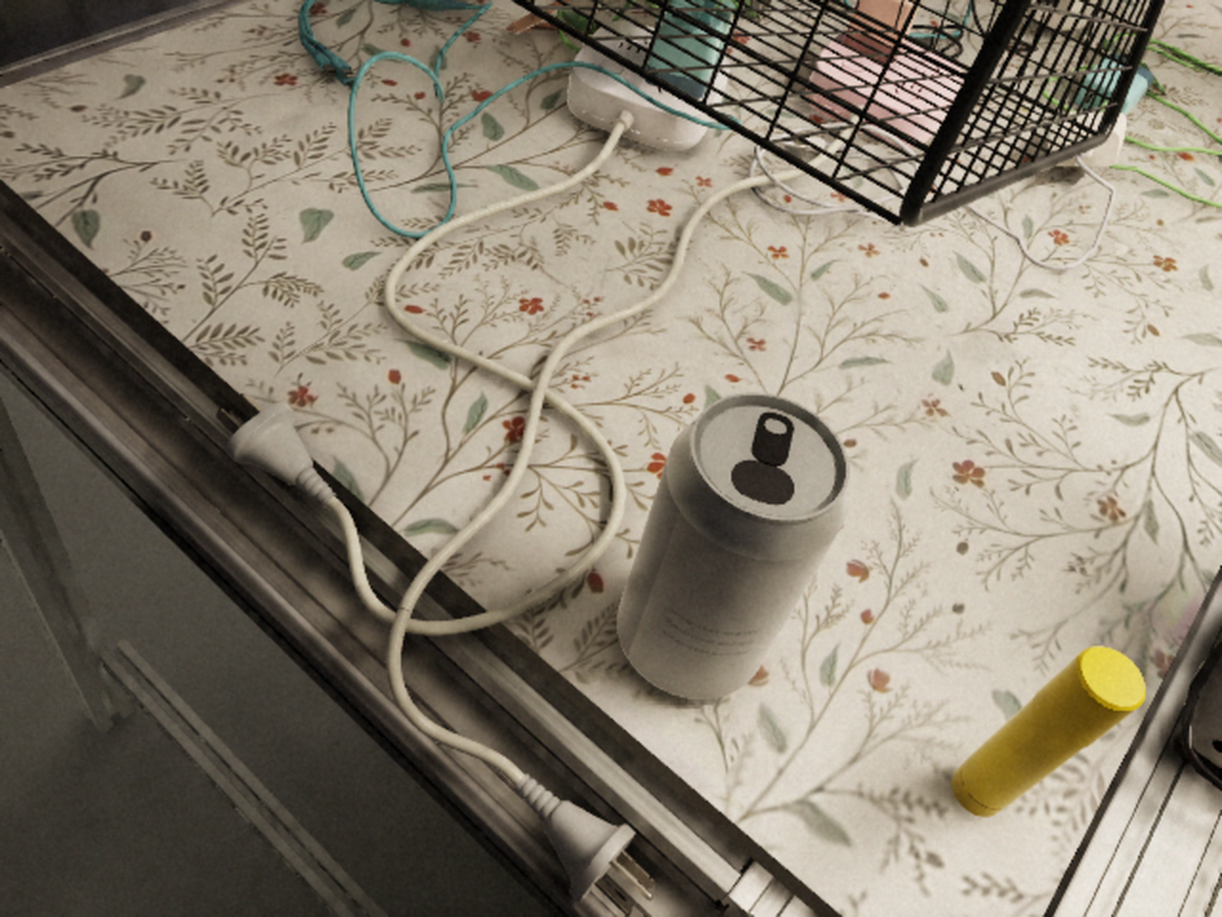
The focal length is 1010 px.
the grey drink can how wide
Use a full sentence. The grey drink can is approximately 6.3 centimeters in width.
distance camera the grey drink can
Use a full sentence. The grey drink can lies at roughly 33.8 centimeters from the camera.
